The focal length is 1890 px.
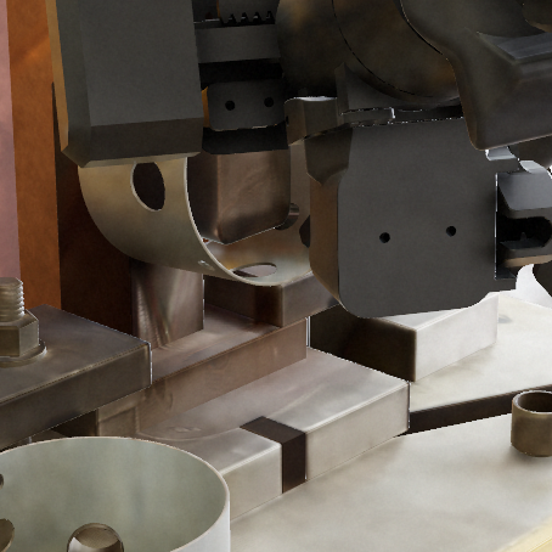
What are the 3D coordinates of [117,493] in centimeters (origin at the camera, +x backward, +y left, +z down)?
(-73.0, 6.1, 8.4)

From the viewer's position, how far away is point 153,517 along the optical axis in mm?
729

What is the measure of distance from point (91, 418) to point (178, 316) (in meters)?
0.082

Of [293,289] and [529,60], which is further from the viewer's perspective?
[293,289]

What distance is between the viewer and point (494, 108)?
449 mm

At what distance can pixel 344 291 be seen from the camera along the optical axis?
0.542 metres

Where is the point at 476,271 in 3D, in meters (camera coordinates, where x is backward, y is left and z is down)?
(-0.551, -0.058, -0.001)

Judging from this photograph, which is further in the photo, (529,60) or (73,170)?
(73,170)

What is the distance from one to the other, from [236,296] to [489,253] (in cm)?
36.8

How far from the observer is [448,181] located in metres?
0.540

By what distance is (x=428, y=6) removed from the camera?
0.453 metres

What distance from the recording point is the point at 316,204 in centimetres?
55.5

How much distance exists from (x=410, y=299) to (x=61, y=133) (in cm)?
11.5

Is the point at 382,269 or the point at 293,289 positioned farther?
the point at 293,289

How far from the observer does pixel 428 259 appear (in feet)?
1.791

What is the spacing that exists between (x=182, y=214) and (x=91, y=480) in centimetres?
11.7

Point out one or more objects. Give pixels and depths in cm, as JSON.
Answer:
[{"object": "metal sleeve", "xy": [531, 435], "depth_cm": 86.3}]

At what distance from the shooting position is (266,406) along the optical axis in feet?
2.827
